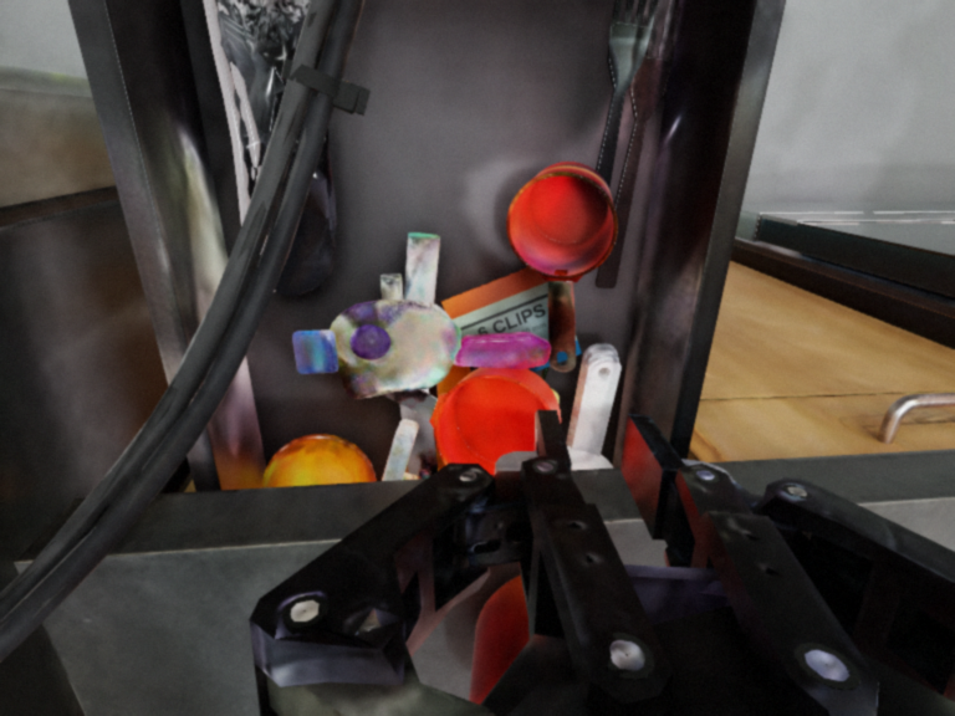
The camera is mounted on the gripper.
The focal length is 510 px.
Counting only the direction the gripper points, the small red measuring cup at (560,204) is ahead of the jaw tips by 15.4 cm.
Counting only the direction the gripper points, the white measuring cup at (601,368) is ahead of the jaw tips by 14.8 cm.
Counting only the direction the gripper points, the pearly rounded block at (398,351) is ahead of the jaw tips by 11.2 cm.
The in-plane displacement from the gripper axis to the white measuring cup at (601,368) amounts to 3.2 cm to the right and 2.2 cm down.
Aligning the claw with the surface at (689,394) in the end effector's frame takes 7.6 cm to the right and 2.7 cm down.
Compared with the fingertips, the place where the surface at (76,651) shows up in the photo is lower.
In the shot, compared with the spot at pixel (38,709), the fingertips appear higher.
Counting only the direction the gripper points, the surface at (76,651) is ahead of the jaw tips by 1.2 cm.
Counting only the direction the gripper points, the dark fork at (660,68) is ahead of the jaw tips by 16.2 cm.
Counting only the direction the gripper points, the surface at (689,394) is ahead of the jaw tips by 11.7 cm.
